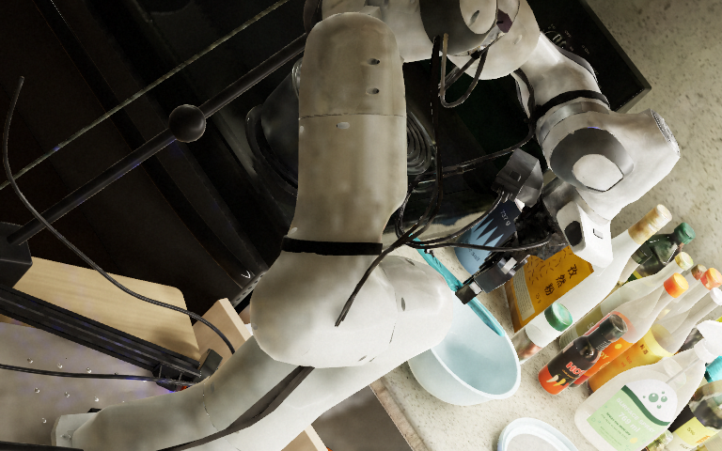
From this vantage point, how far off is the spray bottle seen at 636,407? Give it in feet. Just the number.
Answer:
7.8
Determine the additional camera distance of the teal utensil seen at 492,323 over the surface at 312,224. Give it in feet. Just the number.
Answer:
1.9
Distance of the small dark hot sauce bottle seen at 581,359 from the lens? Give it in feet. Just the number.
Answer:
7.9
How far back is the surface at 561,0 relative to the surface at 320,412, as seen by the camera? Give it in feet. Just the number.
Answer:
2.7
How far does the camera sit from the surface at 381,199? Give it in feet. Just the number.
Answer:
5.4
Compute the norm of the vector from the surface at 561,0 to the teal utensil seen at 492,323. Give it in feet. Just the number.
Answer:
2.0
